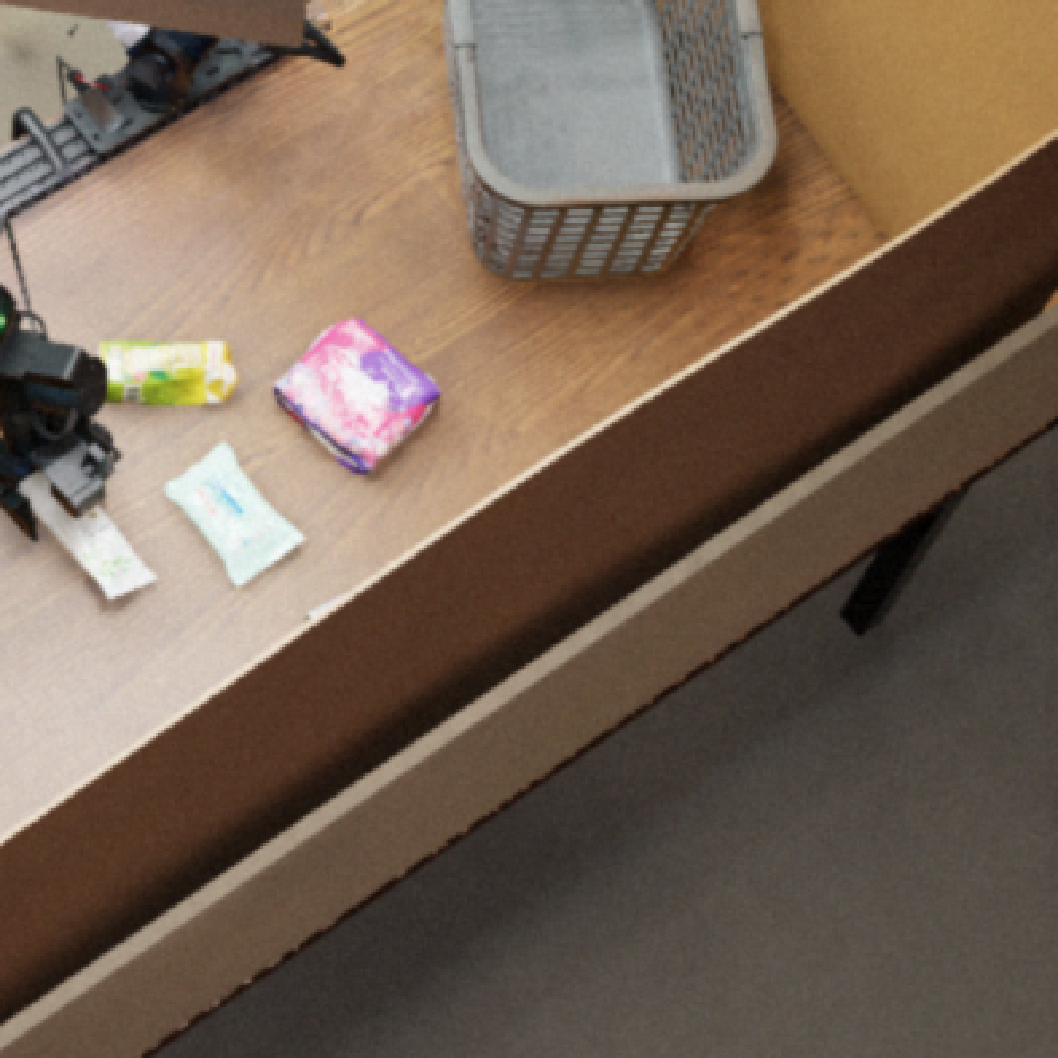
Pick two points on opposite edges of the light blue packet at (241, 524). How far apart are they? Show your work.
True span ≈ 12.8 cm
Edges: (196, 464), (271, 563)
Span in the image = √((271 − 196)² + (563 − 464)²) = 124 px
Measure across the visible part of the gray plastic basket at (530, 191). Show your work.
True span ≈ 31.1 cm
Edges: (456, 143), (775, 127)
Span in the image = √((775 − 456)² + (143 − 127)²) = 319 px
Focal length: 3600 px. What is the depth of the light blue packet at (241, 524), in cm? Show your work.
Depth = focal length × true span / span in the image = 3600 × 12.8 / 124 = 371.6 cm
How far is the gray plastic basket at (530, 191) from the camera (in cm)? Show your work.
Depth = focal length × true span / span in the image = 3600 × 31.1 / 319 = 351.0 cm
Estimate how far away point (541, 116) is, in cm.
375.2
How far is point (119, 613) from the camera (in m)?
3.553
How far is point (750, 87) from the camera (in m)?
3.500
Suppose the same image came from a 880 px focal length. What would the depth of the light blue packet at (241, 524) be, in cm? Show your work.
Depth = focal length × true span / span in the image = 880 × 12.8 / 124 = 90.8 cm
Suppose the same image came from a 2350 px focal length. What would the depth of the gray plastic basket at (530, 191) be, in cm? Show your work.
Depth = focal length × true span / span in the image = 2350 × 31.1 / 319 = 229.1 cm
